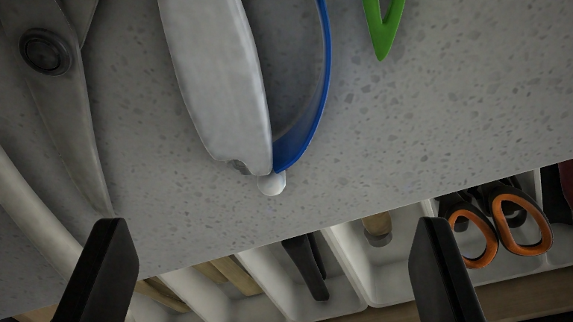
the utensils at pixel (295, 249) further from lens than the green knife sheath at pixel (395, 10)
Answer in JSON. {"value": true}
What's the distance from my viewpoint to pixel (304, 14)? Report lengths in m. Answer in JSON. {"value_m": 0.166}
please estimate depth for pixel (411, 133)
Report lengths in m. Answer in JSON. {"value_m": 0.203}
